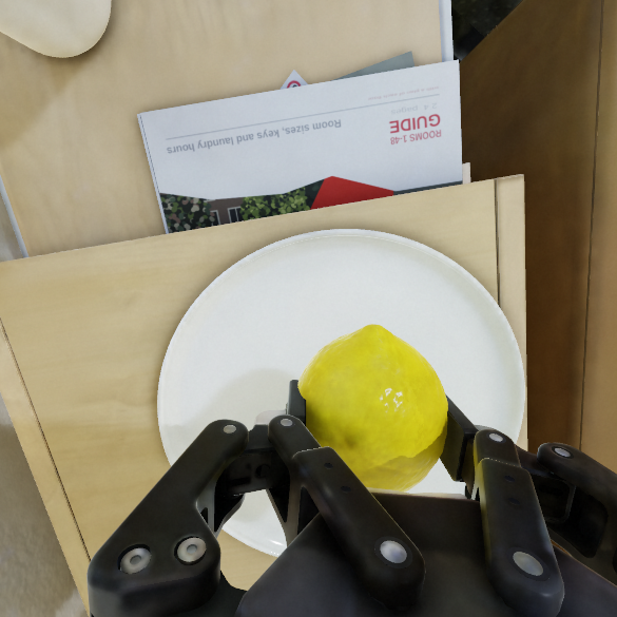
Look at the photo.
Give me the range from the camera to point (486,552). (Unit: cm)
About 7.2 centimeters from the camera.

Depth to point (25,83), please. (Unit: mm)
Maybe 243 millimeters.

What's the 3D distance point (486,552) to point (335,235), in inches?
Estimated: 7.1 inches.

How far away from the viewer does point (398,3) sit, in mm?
242 millimeters, roughly.

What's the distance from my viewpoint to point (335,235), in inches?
Point (335,235) sits about 8.8 inches away.

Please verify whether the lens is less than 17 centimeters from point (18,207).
no

